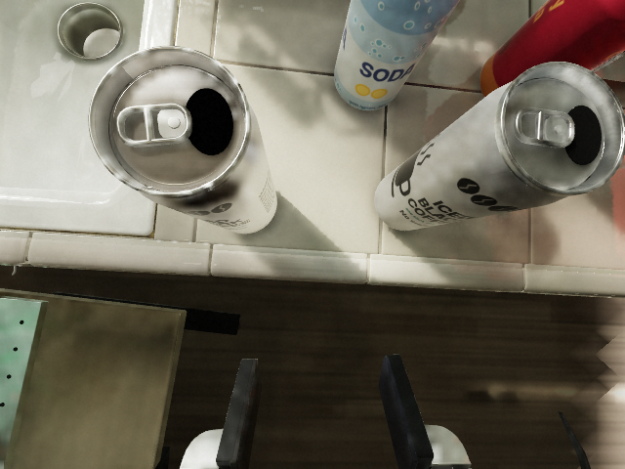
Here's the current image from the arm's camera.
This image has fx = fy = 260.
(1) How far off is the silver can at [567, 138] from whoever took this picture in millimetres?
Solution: Its depth is about 105 millimeters.
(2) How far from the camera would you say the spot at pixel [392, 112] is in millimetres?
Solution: I'd say 265 millimeters.
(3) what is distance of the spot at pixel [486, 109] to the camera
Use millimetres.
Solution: Close to 111 millimeters.
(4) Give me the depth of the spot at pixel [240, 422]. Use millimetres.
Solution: It's about 91 millimeters away.
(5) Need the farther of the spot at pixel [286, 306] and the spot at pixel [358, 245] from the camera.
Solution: Probably the spot at pixel [286, 306].
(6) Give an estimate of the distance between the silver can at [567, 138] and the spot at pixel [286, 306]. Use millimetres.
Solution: It comes to 1112 millimeters.
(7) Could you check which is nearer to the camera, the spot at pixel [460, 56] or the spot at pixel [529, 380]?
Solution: That would be the spot at pixel [460, 56].
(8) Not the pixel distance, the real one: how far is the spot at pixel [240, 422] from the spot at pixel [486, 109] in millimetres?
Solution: 154 millimeters or so.
